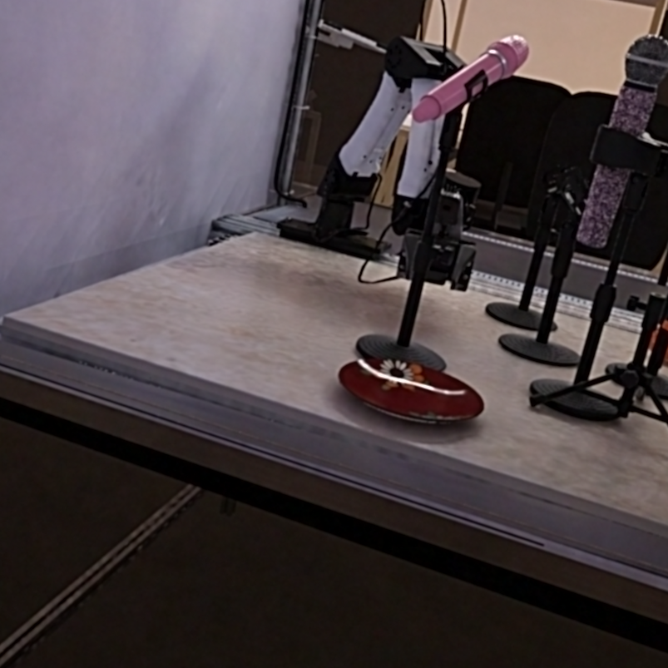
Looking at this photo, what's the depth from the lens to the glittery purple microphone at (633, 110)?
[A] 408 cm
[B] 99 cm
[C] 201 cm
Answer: B
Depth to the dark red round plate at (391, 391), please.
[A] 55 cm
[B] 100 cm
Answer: B
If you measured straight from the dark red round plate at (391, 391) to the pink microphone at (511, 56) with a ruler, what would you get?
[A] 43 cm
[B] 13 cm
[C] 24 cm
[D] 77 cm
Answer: A
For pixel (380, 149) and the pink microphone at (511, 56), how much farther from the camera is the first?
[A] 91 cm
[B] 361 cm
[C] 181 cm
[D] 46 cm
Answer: D
